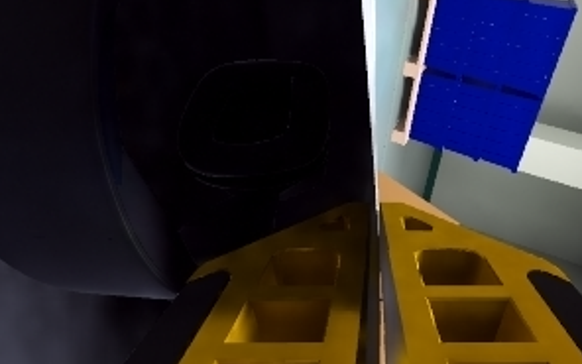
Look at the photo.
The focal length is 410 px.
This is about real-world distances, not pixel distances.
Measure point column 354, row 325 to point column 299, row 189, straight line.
20.6 cm
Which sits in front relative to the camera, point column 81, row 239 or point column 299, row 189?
point column 81, row 239
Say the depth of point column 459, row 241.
6.6 cm
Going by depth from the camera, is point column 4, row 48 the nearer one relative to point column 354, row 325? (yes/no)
no
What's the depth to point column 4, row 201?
11.7 cm
